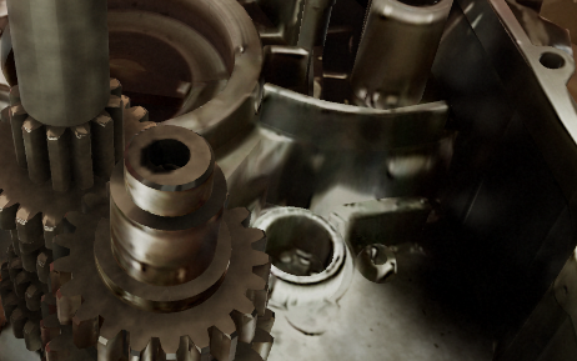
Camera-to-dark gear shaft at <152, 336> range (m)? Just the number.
0.15

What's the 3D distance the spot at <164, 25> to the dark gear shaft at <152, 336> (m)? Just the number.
0.20

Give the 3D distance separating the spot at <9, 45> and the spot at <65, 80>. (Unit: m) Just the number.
0.14

